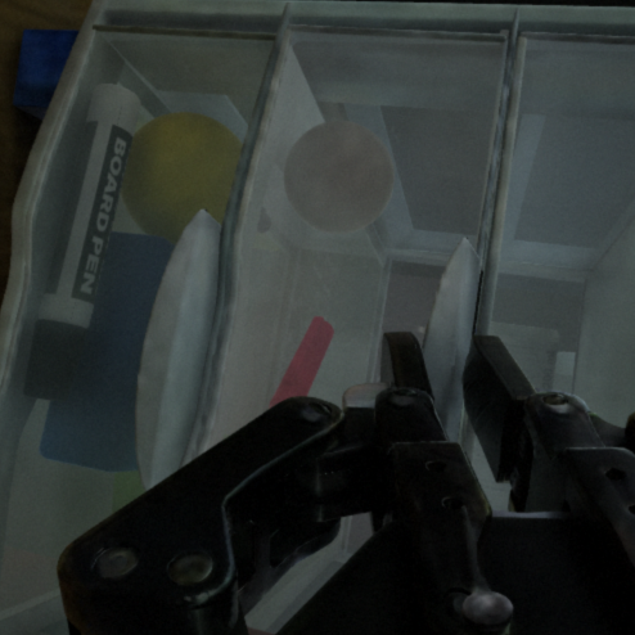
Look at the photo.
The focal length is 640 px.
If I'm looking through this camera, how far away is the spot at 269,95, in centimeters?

21.5 cm

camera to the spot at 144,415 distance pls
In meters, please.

0.186 m

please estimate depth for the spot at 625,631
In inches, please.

3.1 in

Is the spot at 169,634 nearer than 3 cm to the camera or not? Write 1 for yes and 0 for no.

0

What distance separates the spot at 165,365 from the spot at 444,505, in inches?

4.6 in

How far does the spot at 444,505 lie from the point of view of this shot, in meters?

0.089 m

